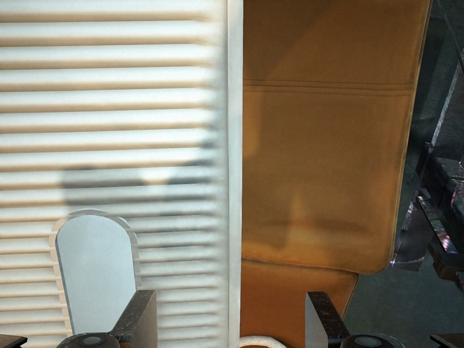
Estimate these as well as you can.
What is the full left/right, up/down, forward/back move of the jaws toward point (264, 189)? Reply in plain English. The move is 3.9 centimeters to the right, 0.7 centimeters up and 40.7 centimeters forward.
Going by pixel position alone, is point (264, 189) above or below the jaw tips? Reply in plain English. Point (264, 189) appears above the jaw tips in the 2D image.
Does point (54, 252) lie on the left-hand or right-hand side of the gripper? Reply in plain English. My answer: left.
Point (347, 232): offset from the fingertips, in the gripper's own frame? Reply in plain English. The TCP reaches point (347, 232) after a tool-frame translation of 13.7 centimeters to the right, 4.4 centimeters down and 40.1 centimeters forward.
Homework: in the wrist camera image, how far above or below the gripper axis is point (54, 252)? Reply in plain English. Shift 2.2 centimeters up to line up.
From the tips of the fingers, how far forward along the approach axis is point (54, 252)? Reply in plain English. 0.6 centimeters or so.
